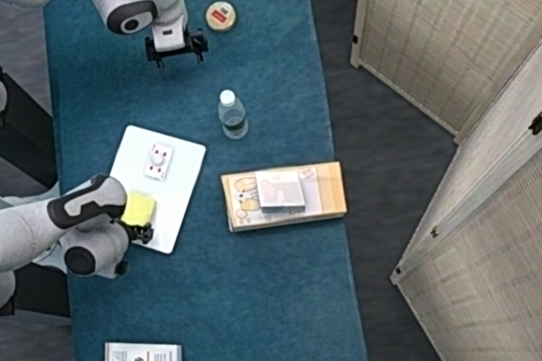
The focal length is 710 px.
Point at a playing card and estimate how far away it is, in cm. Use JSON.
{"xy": [161, 171], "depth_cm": 181.4}
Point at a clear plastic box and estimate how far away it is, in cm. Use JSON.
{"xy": [278, 192], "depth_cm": 161.8}
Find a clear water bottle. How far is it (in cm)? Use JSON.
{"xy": [237, 119], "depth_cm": 167.8}
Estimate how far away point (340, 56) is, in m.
2.546
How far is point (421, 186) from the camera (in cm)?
245.2
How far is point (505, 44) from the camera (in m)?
1.752
